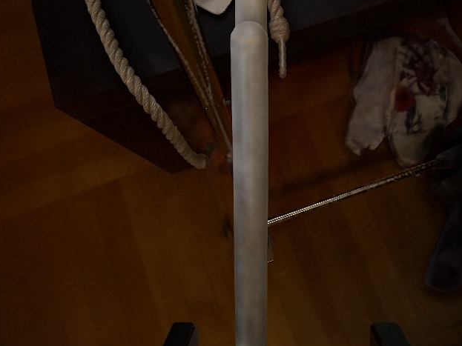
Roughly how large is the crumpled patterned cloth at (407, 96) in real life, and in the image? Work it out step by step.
Physical size ≈ 22.4 cm
Opposite edges: (390, 146), (429, 37)
Size in the image = √((429 − 390)² + (146 − 37)²) = 116 px
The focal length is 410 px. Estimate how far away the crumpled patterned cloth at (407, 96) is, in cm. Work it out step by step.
Depth = focal length × physical size / size in the image = 410 × 22.4 / 116 = 79.2 cm
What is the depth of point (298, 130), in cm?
80.5
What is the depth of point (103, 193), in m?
0.77
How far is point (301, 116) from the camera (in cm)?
81.2
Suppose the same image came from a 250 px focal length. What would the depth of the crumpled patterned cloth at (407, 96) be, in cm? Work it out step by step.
Depth = focal length × physical size / size in the image = 250 × 22.4 / 116 = 48.3 cm
